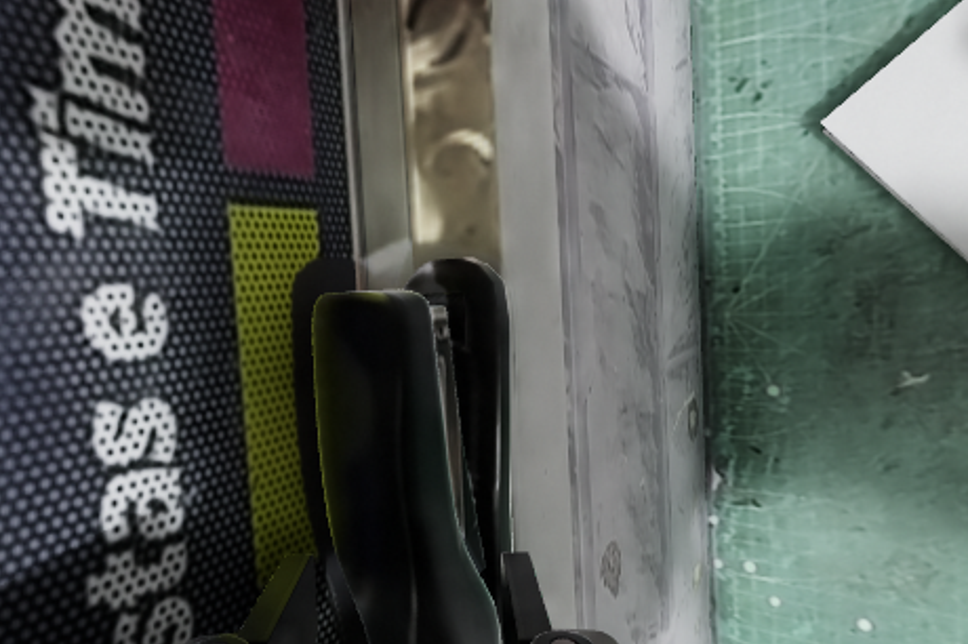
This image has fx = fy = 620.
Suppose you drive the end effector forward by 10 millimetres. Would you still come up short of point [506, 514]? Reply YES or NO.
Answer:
YES
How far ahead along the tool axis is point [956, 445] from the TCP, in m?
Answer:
Roughly 0.165 metres ahead of the tips.
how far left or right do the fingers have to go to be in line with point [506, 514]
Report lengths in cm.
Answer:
Just about 2.6 centimetres to the right.
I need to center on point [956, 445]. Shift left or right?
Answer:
right
